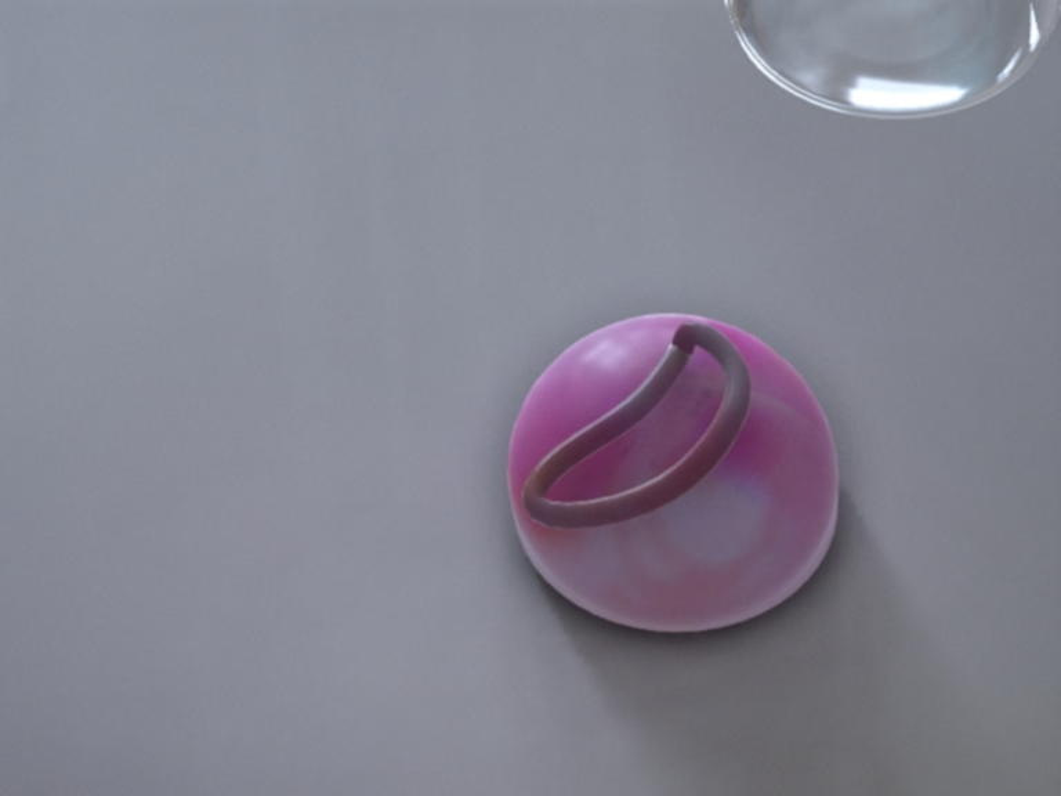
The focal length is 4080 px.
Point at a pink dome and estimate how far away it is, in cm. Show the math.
Position in the image: (612, 453)
Edge pixels: (507, 472), (838, 472)
Size in pixels = 838 - 507 = 331 px
Real size ~ 4.7 cm
Depth = focal length * real size / size in pixels = 4080 * 4.7 / 331 = 57.9 cm
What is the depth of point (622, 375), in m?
0.572
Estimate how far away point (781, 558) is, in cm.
57.0
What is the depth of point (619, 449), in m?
0.566
